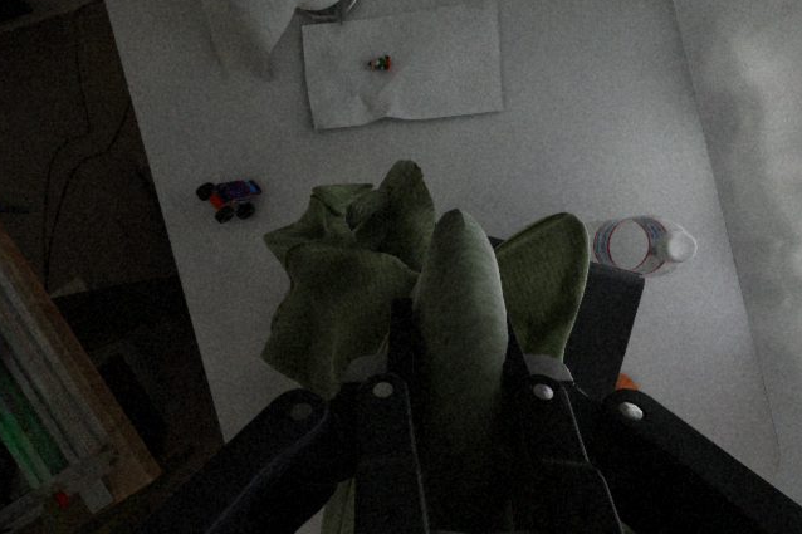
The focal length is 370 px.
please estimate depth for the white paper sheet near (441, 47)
527 millimeters.
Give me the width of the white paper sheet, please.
The white paper sheet: about 153 millimeters.
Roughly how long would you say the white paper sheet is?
Maybe 277 millimeters.
